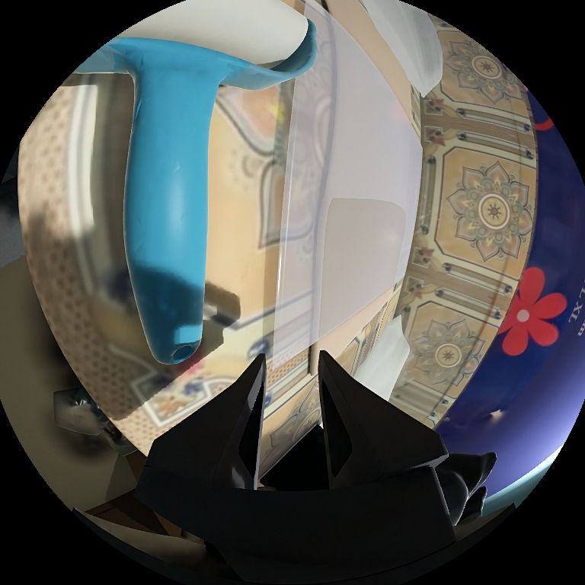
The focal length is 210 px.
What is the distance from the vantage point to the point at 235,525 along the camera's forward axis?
0.91 inches

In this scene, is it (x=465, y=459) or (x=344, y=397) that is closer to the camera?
(x=344, y=397)

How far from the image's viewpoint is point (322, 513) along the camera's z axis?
26 mm

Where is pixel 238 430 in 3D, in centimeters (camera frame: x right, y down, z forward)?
(-1.6, 4.0, 5.2)

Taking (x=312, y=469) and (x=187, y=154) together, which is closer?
(x=187, y=154)

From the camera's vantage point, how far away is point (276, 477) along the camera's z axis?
24.4 centimetres

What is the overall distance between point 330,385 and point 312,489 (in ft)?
0.915

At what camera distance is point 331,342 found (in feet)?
0.732

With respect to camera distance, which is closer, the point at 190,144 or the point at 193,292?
the point at 190,144

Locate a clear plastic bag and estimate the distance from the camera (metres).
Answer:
[364,231], 0.198 metres

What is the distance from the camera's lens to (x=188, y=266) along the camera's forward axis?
0.181 ft

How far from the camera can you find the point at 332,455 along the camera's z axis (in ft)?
0.238

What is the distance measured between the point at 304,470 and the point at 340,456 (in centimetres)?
26.3

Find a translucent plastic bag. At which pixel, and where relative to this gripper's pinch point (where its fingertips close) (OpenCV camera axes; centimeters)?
[426, 90], offset (30.4, -49.6, 14.9)

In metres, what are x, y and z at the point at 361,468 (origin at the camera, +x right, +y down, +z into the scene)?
(0.018, 0.046, 0.040)

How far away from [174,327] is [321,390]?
0.239 ft

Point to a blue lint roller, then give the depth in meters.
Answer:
[175, 285], 0.055 meters

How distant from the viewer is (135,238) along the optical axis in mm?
42

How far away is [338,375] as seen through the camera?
7.6 cm

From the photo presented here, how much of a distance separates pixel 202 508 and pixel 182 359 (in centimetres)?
6.7
